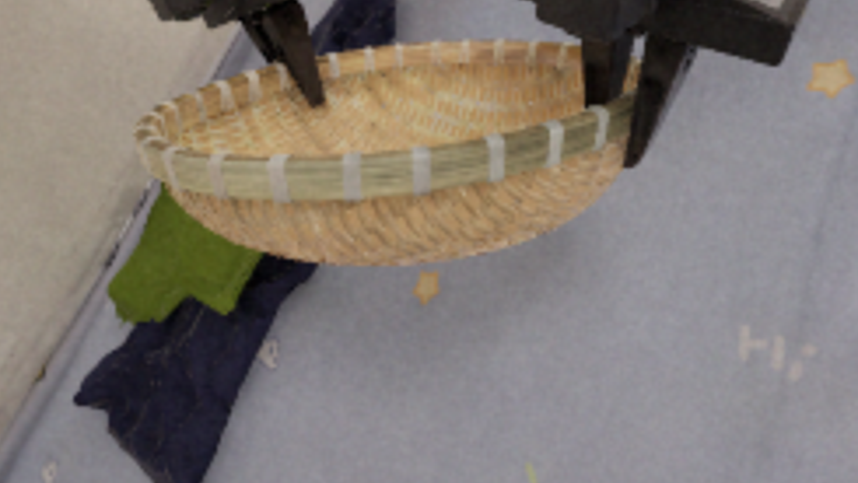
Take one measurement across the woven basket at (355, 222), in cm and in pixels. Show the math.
Real span ≈ 19.7 cm
Opposite edges: (161, 180), (629, 131)
Span in the image = √((629 - 161)² + (180 - 131)²) = 471 px
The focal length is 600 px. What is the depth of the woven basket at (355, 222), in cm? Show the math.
Distance from the camera = focal length · real span / span in the image = 600 · 19.7 / 471 = 25.1 cm
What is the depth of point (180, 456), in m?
0.694
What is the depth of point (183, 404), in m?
0.760
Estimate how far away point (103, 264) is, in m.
1.023
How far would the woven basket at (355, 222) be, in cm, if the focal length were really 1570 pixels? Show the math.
Distance from the camera = focal length · real span / span in the image = 1570 · 19.7 / 471 = 65.7 cm
